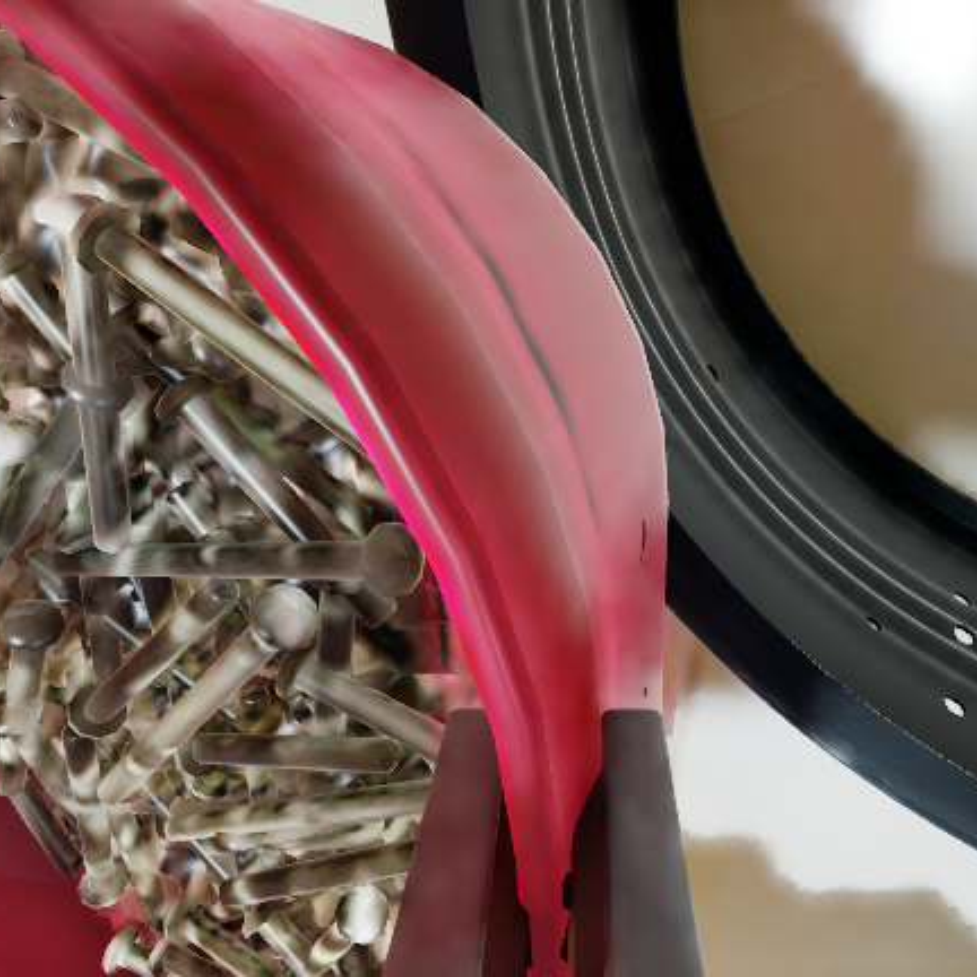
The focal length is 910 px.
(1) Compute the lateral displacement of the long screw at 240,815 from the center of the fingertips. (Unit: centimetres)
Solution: Left by 4.9 cm.
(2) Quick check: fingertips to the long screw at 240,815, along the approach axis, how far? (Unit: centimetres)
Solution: 3.9 cm.
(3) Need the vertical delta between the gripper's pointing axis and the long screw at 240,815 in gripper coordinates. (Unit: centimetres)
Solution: Down by 4.1 cm.
